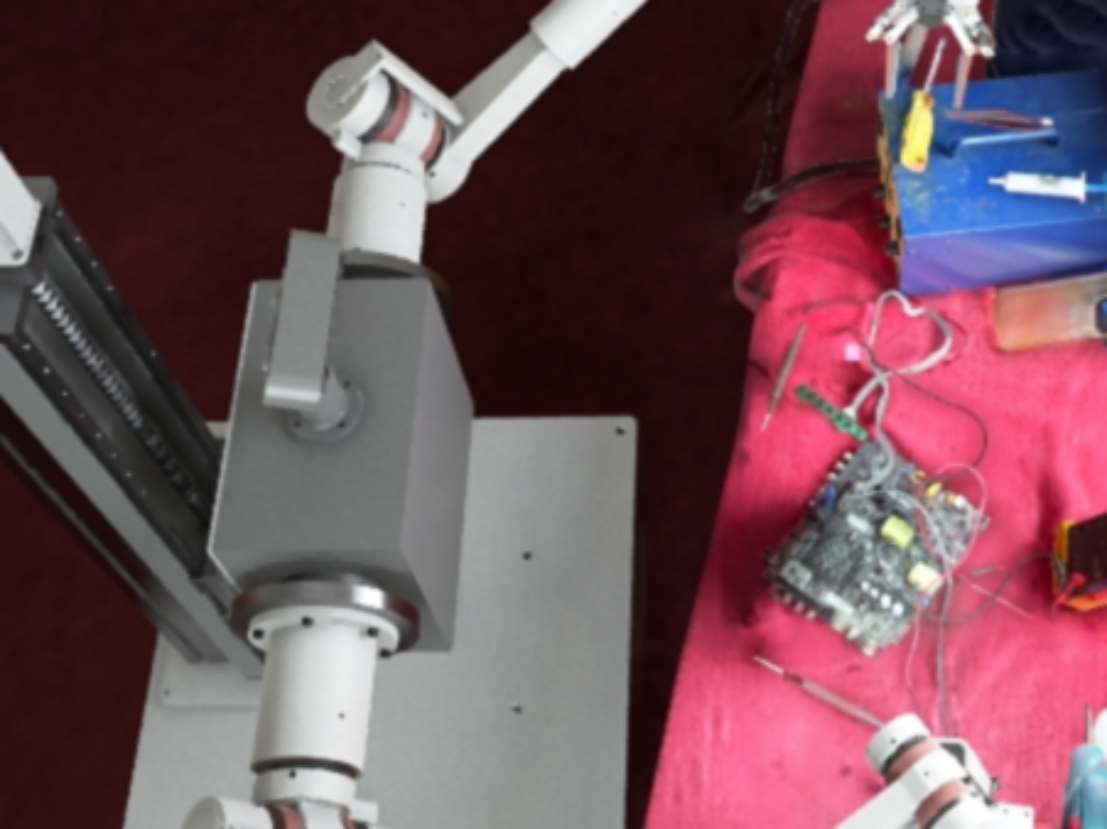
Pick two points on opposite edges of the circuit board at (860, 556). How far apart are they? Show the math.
Physical size: about 18.0 cm
Edge pixels: (817, 615), (922, 473)
Size in the image = sqrt((922 - 817)^2 + (615 - 473)^2) = 177 px
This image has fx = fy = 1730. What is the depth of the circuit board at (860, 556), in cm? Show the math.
Distance = focal length * physical size / size in the image = 1730 * 18.0 / 177 = 175.9 cm
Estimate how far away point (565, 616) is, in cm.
206.6
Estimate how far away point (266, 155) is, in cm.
291.2
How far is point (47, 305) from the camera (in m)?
1.378
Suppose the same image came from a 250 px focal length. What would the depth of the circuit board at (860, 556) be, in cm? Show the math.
Distance = focal length * physical size / size in the image = 250 * 18.0 / 177 = 25.4 cm
